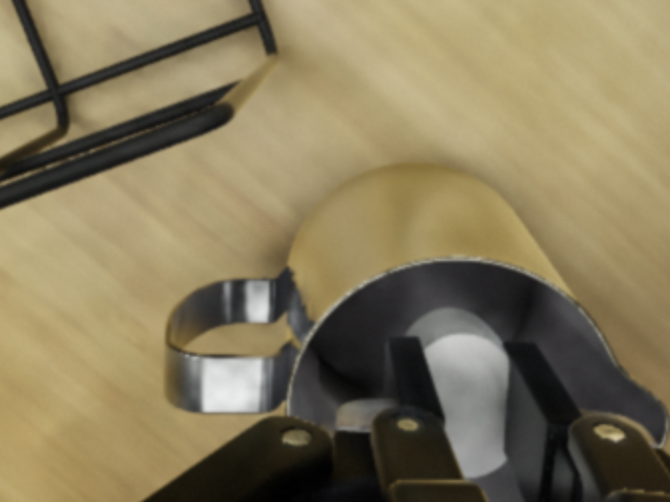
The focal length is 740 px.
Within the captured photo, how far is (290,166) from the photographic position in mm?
226

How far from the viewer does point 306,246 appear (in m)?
0.205

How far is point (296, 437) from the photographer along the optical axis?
117 millimetres

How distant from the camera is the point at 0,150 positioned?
0.224 meters

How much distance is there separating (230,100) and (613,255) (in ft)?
0.514

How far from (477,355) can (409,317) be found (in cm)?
8.0

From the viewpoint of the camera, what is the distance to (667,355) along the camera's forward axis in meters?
0.245

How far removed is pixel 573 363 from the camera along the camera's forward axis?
0.652 ft

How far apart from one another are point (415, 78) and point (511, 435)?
109mm

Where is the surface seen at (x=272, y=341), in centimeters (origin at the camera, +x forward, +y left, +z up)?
(24.3, 2.1, -2.9)

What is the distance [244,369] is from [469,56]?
0.384ft

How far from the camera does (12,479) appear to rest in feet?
0.844

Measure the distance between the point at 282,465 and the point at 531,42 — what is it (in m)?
0.156

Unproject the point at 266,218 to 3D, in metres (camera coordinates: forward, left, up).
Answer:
(0.231, 0.022, 0.011)

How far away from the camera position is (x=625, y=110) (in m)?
0.223

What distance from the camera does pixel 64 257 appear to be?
23.4cm

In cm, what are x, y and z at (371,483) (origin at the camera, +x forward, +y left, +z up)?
(11.8, -0.5, -3.6)
